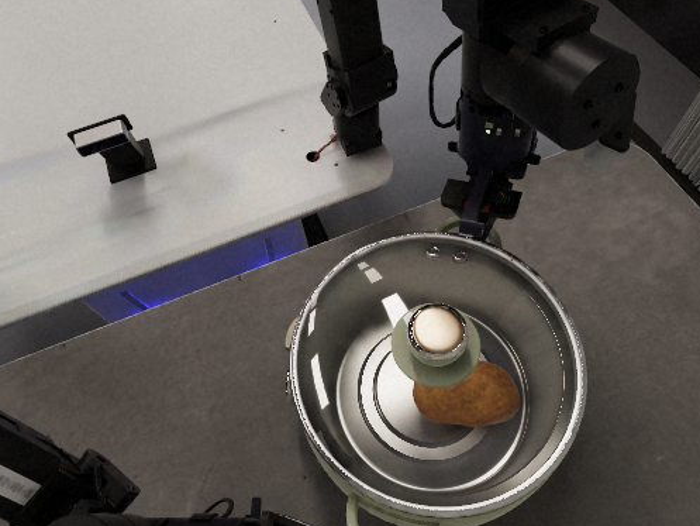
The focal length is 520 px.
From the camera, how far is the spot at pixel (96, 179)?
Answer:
around 73.0 cm
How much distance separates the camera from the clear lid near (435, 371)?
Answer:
around 39.1 cm
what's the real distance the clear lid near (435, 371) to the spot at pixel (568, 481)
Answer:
around 22.4 cm
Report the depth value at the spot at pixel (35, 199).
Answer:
around 72.0 cm
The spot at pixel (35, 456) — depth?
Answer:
around 37.7 cm
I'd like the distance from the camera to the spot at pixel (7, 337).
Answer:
around 147.0 cm
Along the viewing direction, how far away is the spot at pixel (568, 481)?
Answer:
around 50.2 cm
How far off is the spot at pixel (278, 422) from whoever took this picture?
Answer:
around 55.1 cm
